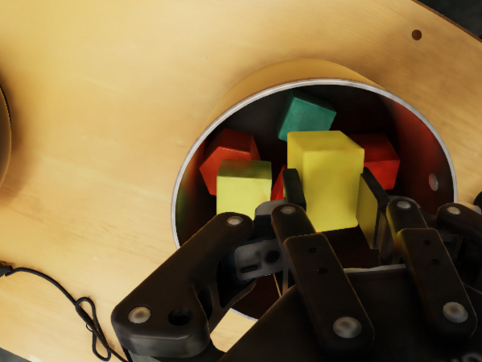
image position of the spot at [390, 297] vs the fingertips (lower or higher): lower
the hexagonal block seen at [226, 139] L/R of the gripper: left
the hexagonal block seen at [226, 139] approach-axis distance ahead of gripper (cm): 8.4
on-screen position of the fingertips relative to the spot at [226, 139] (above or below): below
